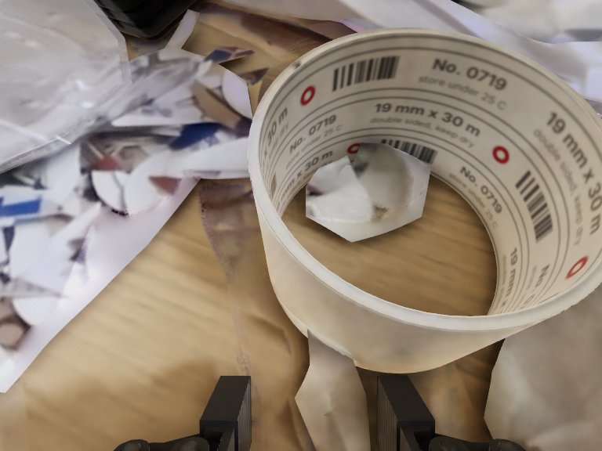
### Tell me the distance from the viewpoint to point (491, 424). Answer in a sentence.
From the lens, point (491, 424) is about 3.7 inches away.

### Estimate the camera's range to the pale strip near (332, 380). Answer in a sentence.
The estimated depth of the pale strip near (332, 380) from the camera is 4.0 inches.

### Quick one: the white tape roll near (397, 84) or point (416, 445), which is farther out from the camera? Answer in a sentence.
Out of point (416, 445) and the white tape roll near (397, 84), the one further from the camera is the white tape roll near (397, 84).

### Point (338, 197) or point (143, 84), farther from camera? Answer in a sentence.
Of point (338, 197) and point (143, 84), the one sitting further away is point (143, 84).

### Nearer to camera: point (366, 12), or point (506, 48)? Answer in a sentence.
Looking at point (366, 12) and point (506, 48), what sits nearer the lens is point (506, 48).

